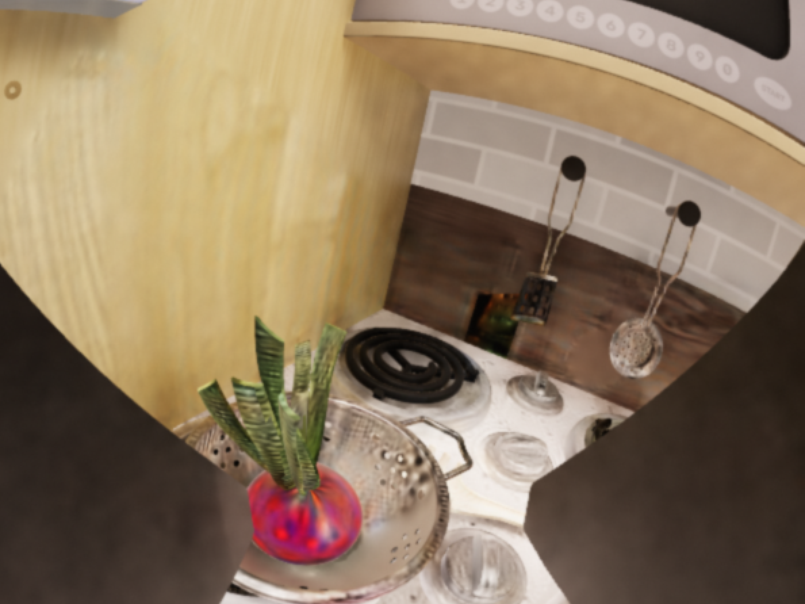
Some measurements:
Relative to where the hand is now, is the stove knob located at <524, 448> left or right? right
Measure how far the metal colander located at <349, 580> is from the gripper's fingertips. ~6.8 centimetres
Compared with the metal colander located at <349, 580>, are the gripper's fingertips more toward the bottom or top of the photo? top
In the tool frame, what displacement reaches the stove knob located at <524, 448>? 9.1 centimetres right, then 5.8 centimetres down, then 14.7 centimetres forward
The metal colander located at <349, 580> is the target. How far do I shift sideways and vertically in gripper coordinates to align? 1.1 centimetres left, then 5.5 centimetres down
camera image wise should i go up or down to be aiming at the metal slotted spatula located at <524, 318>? up
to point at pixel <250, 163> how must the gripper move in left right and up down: 6.6 centimetres left, then 10.6 centimetres up
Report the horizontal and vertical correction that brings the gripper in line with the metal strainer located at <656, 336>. 21.7 centimetres right, then 0.7 centimetres up
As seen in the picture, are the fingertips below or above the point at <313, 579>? above
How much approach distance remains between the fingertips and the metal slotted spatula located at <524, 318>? ~22.8 centimetres
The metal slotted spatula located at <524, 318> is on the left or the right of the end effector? right
